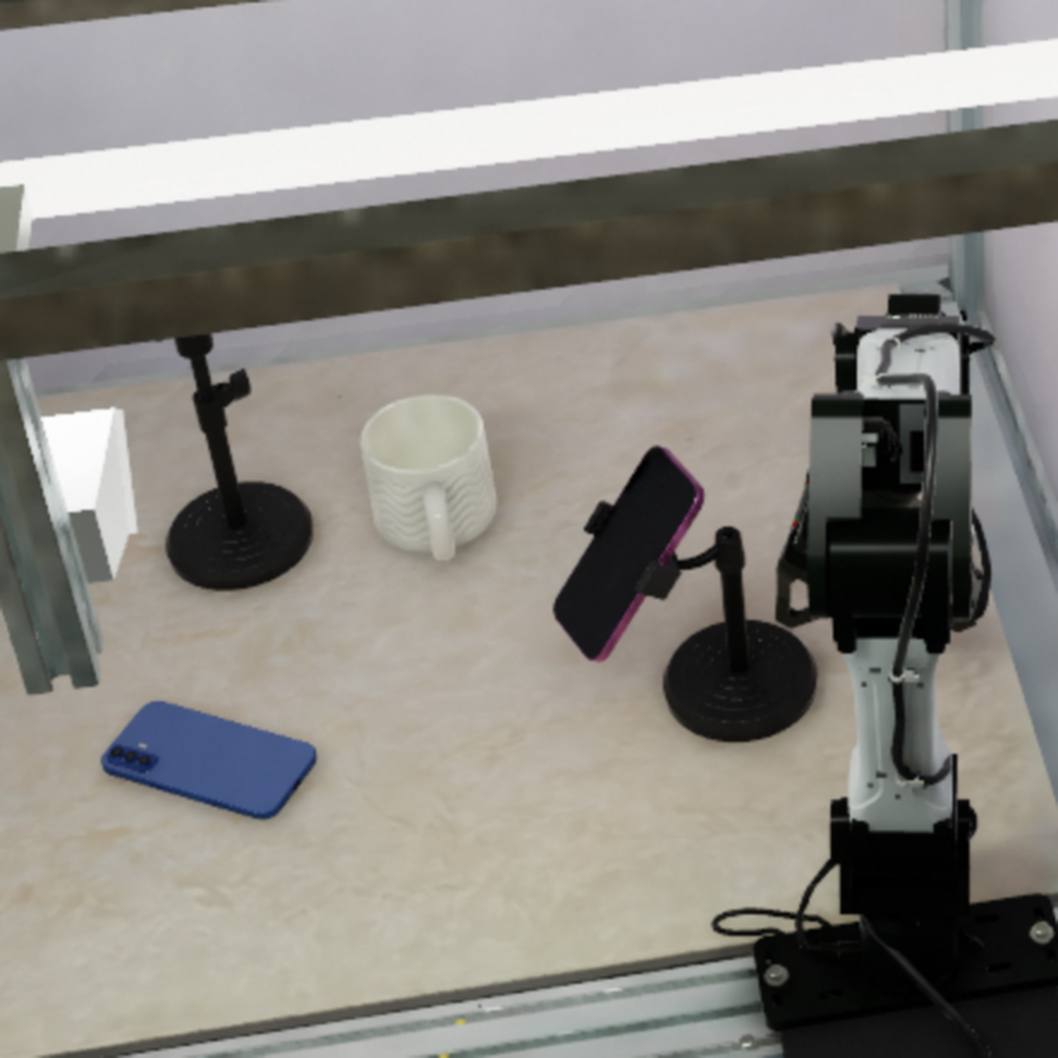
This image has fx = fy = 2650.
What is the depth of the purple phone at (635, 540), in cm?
191.0
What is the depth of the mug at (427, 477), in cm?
204.7
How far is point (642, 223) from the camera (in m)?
1.01
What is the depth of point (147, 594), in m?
2.06
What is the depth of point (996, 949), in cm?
172.6
